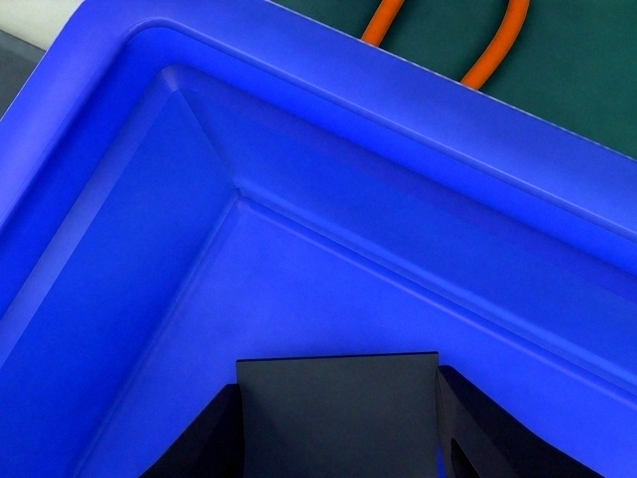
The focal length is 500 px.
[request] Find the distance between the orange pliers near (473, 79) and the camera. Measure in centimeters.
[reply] 14.5cm
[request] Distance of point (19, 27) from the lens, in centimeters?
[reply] 16.7cm
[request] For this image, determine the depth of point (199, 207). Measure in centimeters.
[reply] 13.3cm
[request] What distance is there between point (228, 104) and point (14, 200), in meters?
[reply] 0.043m
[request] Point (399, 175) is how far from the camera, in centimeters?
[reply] 9.6cm
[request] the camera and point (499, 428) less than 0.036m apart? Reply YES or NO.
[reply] NO
